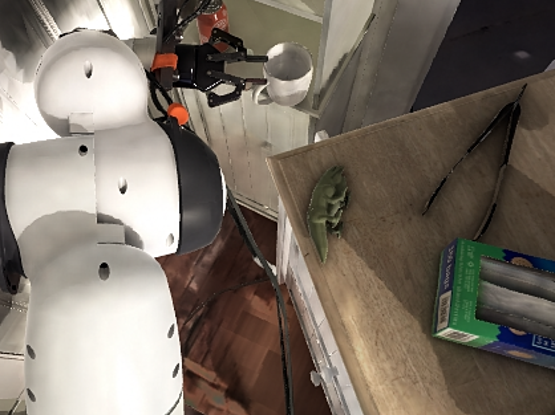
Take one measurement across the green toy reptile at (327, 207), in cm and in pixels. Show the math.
True span ~ 15.0 cm
Opposite edges: (317, 251), (338, 165)
Span in pixels = sqrt((338 - 317)**2 + (251 - 165)**2) = 89 px
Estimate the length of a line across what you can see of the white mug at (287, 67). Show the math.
True span ~ 12.1 cm
Opposite edges: (275, 103), (297, 42)
Span in pixels = sqrt((297 - 275)**2 + (103 - 42)**2) = 65 px
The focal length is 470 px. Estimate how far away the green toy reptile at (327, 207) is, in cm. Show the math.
Depth = focal length * true span / span in pixels = 470 * 15.0 / 89 = 79.2 cm
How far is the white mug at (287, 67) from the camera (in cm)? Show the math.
Depth = focal length * true span / span in pixels = 470 * 12.1 / 65 = 87.5 cm
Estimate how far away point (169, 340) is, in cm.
32.1
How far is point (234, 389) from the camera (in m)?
1.510
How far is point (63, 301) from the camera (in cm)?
28.8
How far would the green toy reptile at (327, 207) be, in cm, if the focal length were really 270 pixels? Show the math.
Depth = focal length * true span / span in pixels = 270 * 15.0 / 89 = 45.5 cm
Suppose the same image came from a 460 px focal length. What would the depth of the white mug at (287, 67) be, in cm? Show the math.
Depth = focal length * true span / span in pixels = 460 * 12.1 / 65 = 85.6 cm
